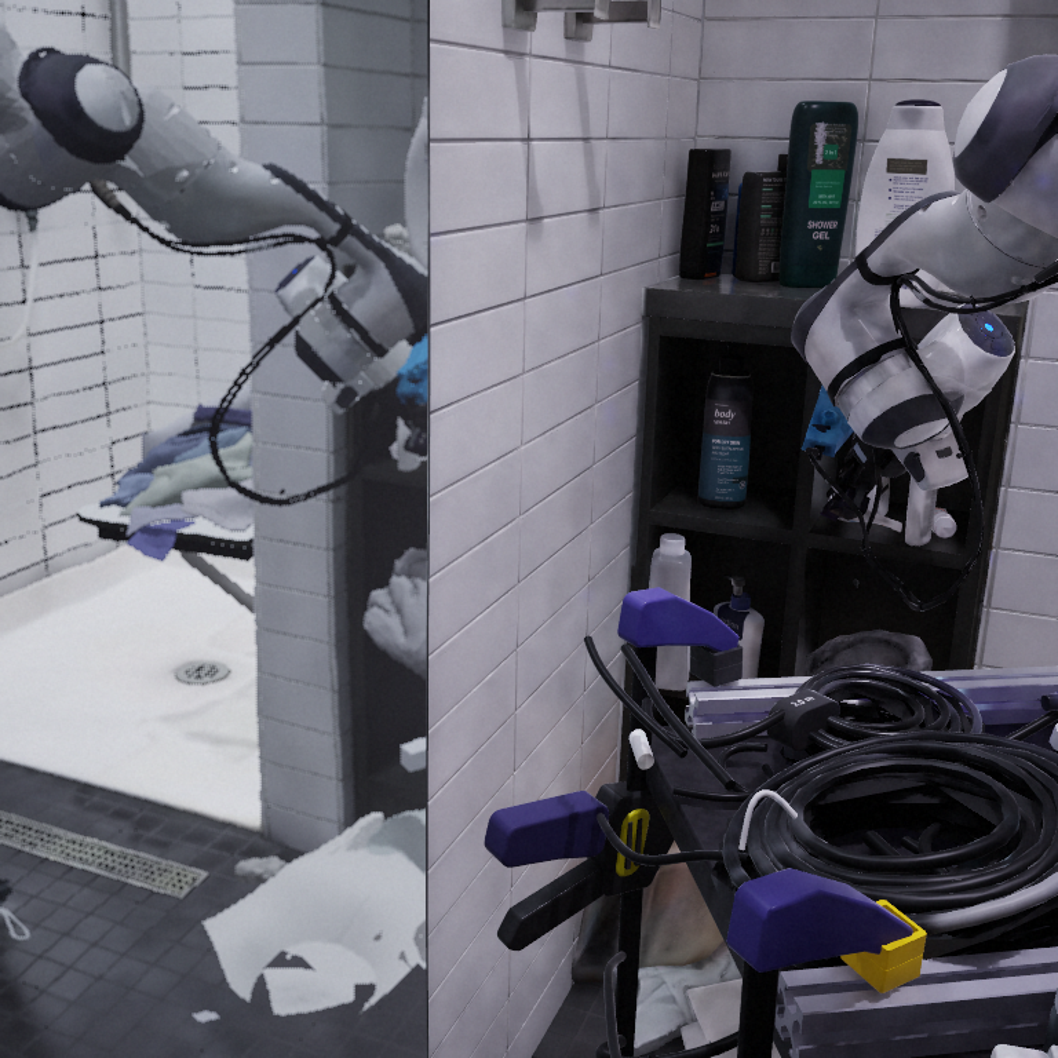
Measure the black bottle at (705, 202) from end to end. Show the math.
Physical size ≈ 14.5 cm
Edge pixels: (700, 262), (711, 147)
Size in pixels = sqrt((711 - 700)^2 + (262 - 147)^2) = 116 px
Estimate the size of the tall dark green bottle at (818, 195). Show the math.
Physical size ≈ 19.8 cm
Edge pixels: (813, 265), (826, 100)
Size in pixels = sqrt((826 - 813)^2 + (265 - 100)^2) = 166 px
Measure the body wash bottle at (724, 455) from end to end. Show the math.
Physical size ≈ 17.6 cm
Edge pixels: (721, 508), (731, 374)
Size in pixels = sqrt((731 - 721)^2 + (508 - 374)^2) = 134 px
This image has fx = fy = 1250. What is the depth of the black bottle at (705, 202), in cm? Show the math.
Distance = focal length * physical size / size in pixels = 1250 * 14.5 / 116 = 156.2 cm
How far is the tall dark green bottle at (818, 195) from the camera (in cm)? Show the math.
Distance = focal length * physical size / size in pixels = 1250 * 19.8 / 166 = 149.1 cm
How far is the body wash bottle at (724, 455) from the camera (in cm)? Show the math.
Distance = focal length * physical size / size in pixels = 1250 * 17.6 / 134 = 164.2 cm
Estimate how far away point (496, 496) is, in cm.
122.1
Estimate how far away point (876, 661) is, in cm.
159.1
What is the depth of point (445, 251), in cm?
104.5
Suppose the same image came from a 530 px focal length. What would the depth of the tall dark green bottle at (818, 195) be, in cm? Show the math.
Distance = focal length * physical size / size in pixels = 530 * 19.8 / 166 = 63.2 cm
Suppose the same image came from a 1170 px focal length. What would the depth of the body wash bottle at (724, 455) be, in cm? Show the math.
Distance = focal length * physical size / size in pixels = 1170 * 17.6 / 134 = 153.7 cm
